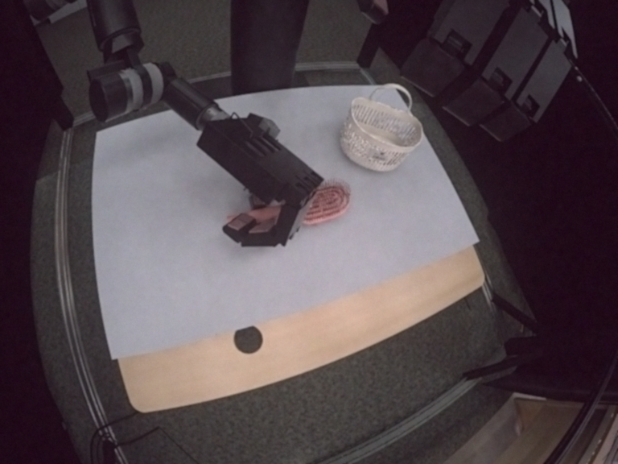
- Which is closer to where the photo was taken from, the white slotted basket seen at <395, 147> or the spot at <523, 238>?
- the white slotted basket seen at <395, 147>
- Which is closer to where the photo was taken from, the pink hairbrush seen at <323, 198> or the spot at <188, 270>?
- the spot at <188, 270>
- Which is closer to where the photo was taken from, the spot at <267, 302> or the spot at <96, 306>?
- the spot at <267, 302>
- Which is closer to where the photo was taken from, the spot at <301, 333> or the spot at <555, 190>?
- the spot at <301, 333>
- What's the distance between the spot at <555, 190> and the spot at <562, 242>?
- approx. 274 mm
- how far away is the spot at <562, 242> from the camera in this shot
- approx. 956 mm
